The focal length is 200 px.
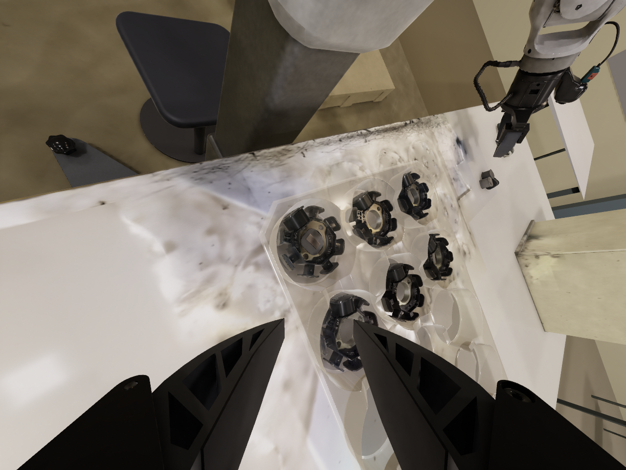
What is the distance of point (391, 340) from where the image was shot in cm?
8.4

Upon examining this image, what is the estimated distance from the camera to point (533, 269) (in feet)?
1.949

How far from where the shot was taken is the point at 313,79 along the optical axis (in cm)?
22.4

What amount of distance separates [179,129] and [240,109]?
0.903 m

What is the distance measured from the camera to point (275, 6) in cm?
14.8

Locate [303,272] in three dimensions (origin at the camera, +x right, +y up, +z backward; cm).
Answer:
(-1.0, -4.3, -23.1)

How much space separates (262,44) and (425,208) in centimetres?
33.9

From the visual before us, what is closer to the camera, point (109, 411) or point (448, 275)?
point (109, 411)

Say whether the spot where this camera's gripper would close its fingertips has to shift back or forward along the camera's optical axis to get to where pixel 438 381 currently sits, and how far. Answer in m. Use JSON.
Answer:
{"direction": "back", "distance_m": 0.046}

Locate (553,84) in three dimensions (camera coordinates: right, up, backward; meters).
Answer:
(0.452, 0.282, -0.378)

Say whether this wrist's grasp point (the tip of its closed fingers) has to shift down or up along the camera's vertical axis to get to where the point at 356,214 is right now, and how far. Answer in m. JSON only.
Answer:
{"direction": "up", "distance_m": 0.085}

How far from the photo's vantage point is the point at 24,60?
2.409 feet

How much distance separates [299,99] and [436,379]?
0.941ft

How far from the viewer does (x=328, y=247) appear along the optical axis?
0.792 feet

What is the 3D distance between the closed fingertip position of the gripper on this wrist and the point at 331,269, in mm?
129

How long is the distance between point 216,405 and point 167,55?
2.657 ft

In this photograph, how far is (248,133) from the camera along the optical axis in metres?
0.293

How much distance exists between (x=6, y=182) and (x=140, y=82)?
616 mm

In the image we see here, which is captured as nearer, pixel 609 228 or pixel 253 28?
pixel 253 28

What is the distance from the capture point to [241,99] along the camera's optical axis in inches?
10.52

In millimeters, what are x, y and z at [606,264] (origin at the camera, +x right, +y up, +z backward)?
(711, -70, -487)

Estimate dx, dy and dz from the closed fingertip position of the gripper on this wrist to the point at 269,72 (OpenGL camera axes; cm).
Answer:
(-4.7, 22.3, -9.4)

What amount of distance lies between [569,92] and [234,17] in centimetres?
59.6

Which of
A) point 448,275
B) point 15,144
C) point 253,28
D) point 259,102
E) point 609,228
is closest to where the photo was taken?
point 253,28

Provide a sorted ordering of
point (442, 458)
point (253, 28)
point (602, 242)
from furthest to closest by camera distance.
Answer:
point (602, 242) > point (253, 28) > point (442, 458)

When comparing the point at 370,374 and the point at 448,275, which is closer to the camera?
the point at 370,374

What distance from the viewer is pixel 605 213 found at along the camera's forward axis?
0.613 m
